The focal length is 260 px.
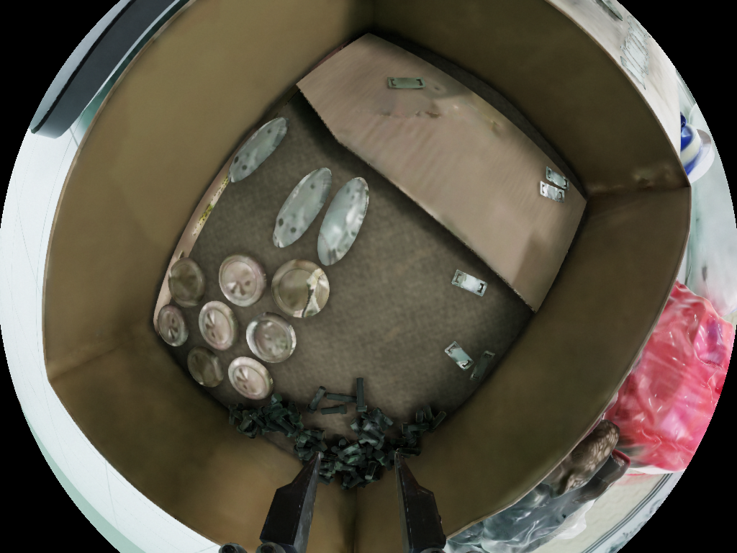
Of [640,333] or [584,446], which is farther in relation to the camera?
[584,446]

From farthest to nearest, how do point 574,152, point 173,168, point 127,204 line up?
point 574,152 → point 173,168 → point 127,204

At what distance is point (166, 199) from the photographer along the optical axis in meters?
0.138

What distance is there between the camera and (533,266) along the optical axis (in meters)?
0.170

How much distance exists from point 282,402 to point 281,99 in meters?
0.260

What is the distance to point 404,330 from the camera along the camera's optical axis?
0.190 meters

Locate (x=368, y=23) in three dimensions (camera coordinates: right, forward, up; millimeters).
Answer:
(0, 147, 222)

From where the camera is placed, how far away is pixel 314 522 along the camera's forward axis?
0.140 m

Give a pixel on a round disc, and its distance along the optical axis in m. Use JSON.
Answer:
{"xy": [277, 335], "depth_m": 0.186}

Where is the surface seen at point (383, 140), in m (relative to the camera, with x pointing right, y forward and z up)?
(0.010, 0.155, 0.091)

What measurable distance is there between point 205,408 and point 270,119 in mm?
260

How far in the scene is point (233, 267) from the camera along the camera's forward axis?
7.05 inches

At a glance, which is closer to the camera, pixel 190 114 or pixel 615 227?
pixel 190 114

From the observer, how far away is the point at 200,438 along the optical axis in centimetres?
15.1

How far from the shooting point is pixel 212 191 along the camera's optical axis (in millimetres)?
177

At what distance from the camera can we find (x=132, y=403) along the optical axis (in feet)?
0.401

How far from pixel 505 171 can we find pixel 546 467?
0.198 meters

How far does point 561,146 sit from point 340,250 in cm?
21.3
